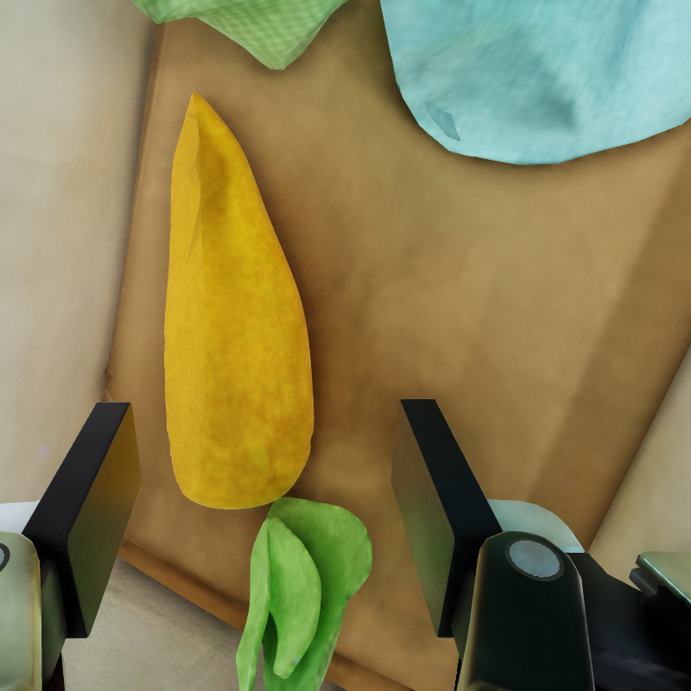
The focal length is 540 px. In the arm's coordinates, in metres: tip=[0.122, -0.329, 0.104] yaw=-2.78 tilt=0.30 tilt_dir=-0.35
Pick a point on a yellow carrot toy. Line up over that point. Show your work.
Yellow carrot toy: pixel (240, 279)
Where the gripper would land: (272, 425)
Error right in the image ≈ -0.009 m
Error up in the image ≈ 0.032 m
Image right, in the arm's axes = (cos(yaw), sin(yaw)) = (cos(-2.78), sin(-2.78)) = (-0.935, -0.354)
Image up, in the arm's axes = (-sin(yaw), cos(yaw)) = (0.354, -0.935)
Move = error right × image right + error up × image up = -0.009 × (-0.935, -0.354) + 0.032 × (0.354, -0.935) = (0.020, -0.027) m
Goal = tip + move = (0.122, -0.329) + (0.020, -0.027) = (0.142, -0.356) m
Length of the move = √(0.020² + (-0.027)²) = 0.034 m
Lined up before moving (within 0.02 m)? 0.034 ≥ 0.02, so no
